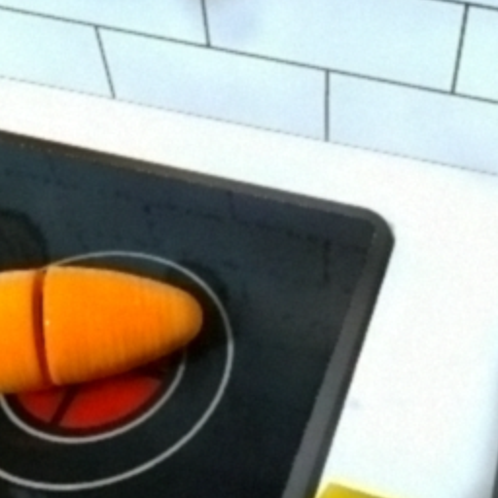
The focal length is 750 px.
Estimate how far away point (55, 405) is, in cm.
23.6
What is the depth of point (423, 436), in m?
0.24
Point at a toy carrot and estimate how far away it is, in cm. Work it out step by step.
Position in the image: (102, 308)
Edge pixels: (40, 325), (199, 325)
Size in the image = 199 - 40 = 159 px
Real size ≈ 4.7 cm
Depth = focal length × real size / size in the image = 750 × 4.7 / 159 = 22.2 cm
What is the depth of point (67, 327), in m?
0.22
